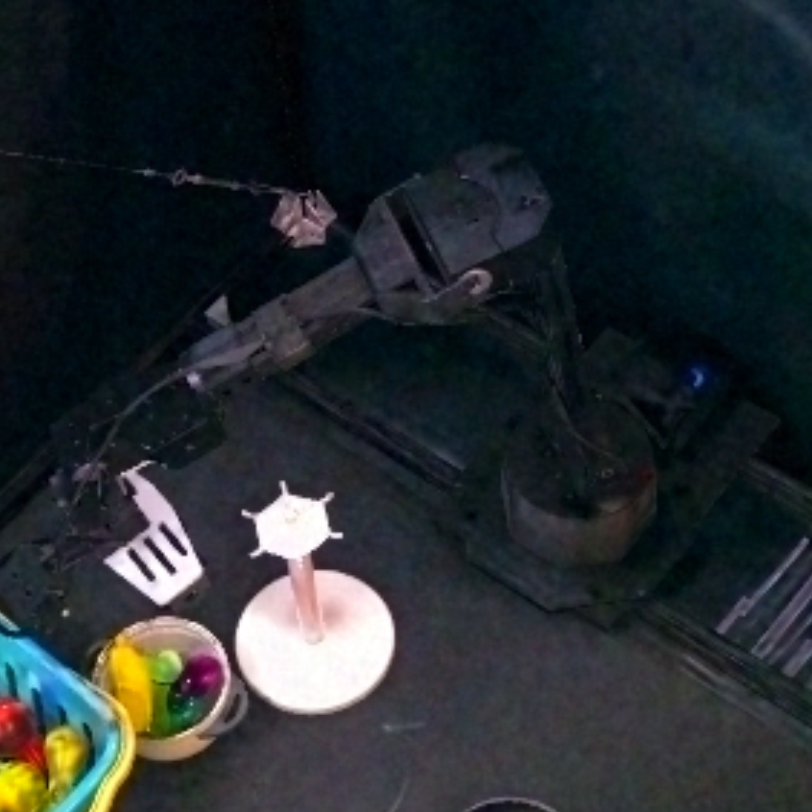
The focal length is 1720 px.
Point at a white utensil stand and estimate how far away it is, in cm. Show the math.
Position in the image: (300, 643)
Endpoints: (253, 597), (379, 597)
Size in the image = 379 - 253 = 126 px
True size: about 11.2 cm
Depth = focal length * true size / size in the image = 1720 * 11.2 / 126 = 152.9 cm
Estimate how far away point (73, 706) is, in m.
1.386
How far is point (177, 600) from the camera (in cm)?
130.0
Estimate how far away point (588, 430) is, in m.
1.361
